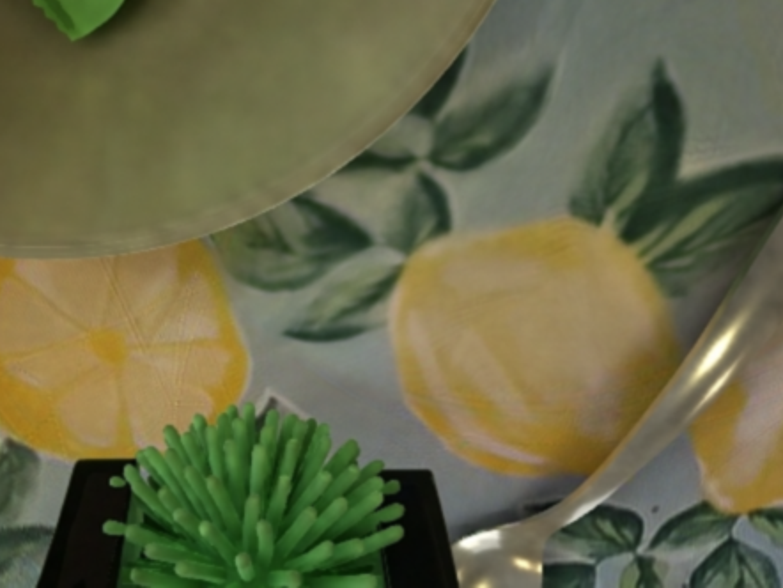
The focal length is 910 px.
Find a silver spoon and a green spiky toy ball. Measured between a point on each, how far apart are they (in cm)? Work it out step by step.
Silver spoon: at (682, 401), depth ~ 20.8 cm
Green spiky toy ball: at (201, 514), depth ~ 9.4 cm
Offset in the image plane ~ 10.3 cm
Depth offset = 20.8 - 9.4 = 11.4 cm
Distance = sqrt(offset in the image plane**2 + depth offset**2) = sqrt(10.3**2 + 11.4**2) = 15.4 cm
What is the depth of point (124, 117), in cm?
16.3
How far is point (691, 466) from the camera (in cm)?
23.3
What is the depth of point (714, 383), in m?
0.21
